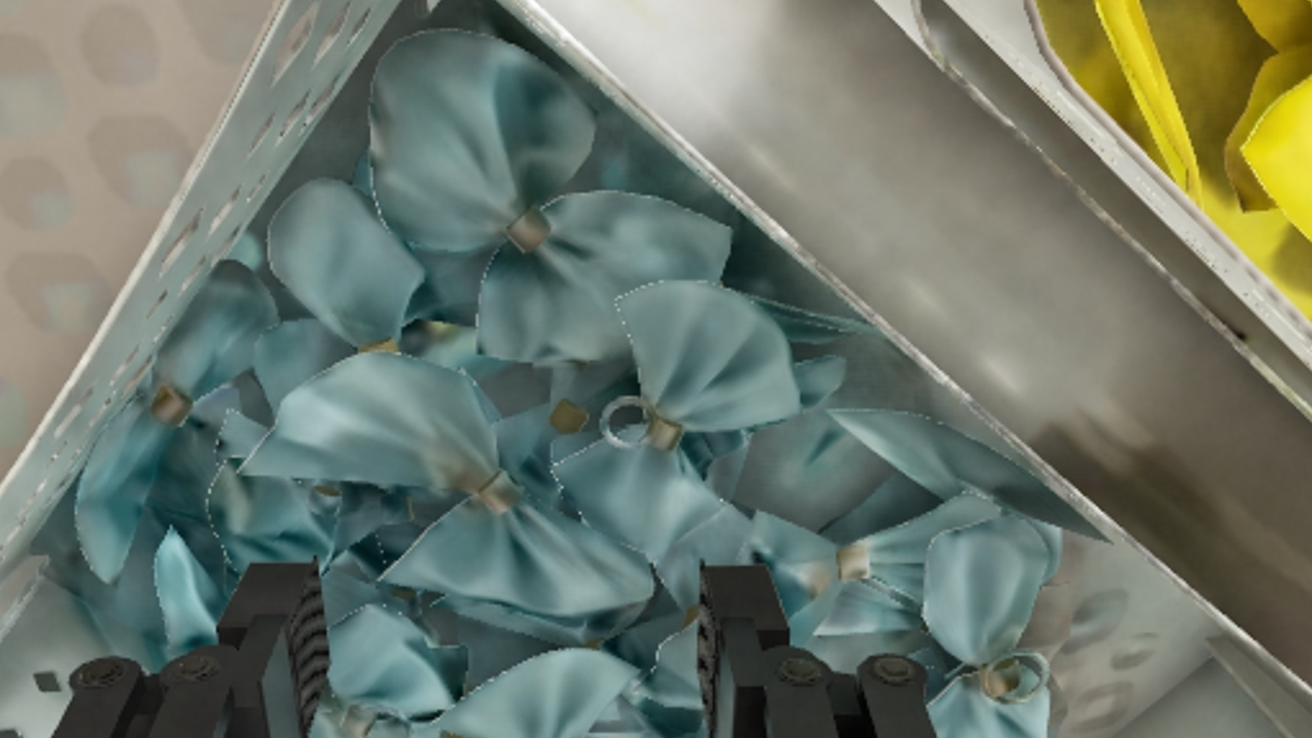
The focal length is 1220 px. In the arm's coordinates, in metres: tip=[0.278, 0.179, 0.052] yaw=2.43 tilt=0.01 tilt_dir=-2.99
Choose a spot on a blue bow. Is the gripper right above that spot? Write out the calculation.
Blue bow: at (364, 430)
Where the gripper would land: (516, 540)
Error right in the picture ≈ -0.021 m
Error up in the picture ≈ 0.019 m
Picture right, in the arm's axes = (cos(yaw), sin(yaw)) = (cos(2.43), sin(2.43)) = (-0.757, 0.653)
Picture up, in the arm's axes = (-sin(yaw), cos(yaw)) = (-0.653, -0.757)
Move = error right × picture right + error up × picture up = -0.021 × (-0.757, 0.653) + 0.019 × (-0.653, -0.757) = (0.003, -0.028) m
New position = tip + move = (0.278, 0.179) + (0.003, -0.028) = (0.281, 0.151) m
Length of the move = √(0.003² + (-0.028)²) = 0.028 m
Lined up (within 0.02 m)? 0.028 ≥ 0.02, so no
